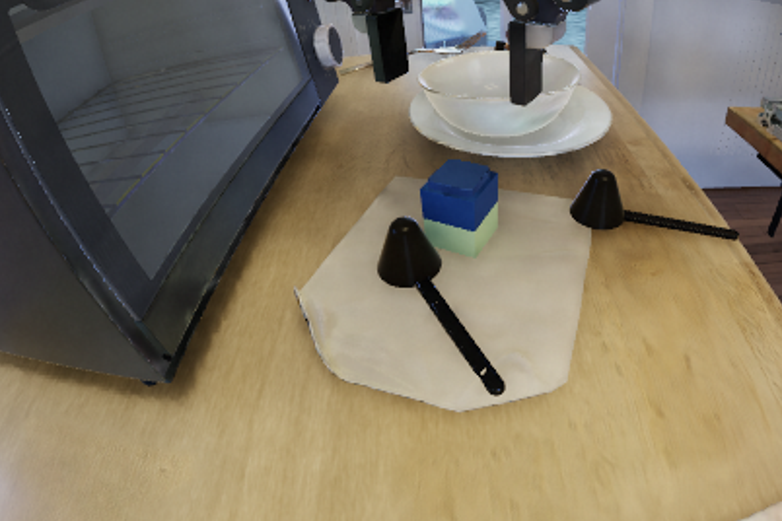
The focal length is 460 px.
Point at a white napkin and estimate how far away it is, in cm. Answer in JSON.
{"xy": [516, 327], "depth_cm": 21.6}
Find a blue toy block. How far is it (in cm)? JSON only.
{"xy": [467, 183], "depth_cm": 23.8}
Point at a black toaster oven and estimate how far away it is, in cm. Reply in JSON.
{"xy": [119, 173], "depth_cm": 15.4}
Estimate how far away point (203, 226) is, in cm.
20.9
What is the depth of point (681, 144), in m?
1.802
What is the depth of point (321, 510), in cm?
14.9
